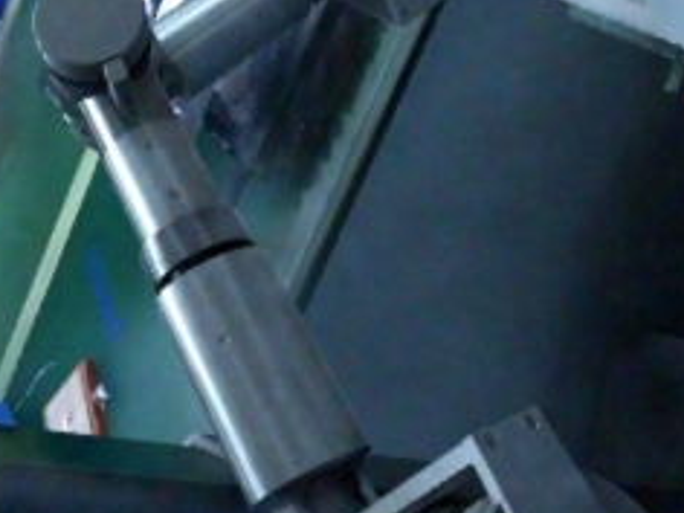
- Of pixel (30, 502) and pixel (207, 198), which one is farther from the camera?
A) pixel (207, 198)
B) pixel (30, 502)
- B)
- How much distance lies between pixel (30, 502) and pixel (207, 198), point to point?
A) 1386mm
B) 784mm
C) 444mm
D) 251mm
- D)
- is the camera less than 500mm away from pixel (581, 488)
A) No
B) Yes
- B)
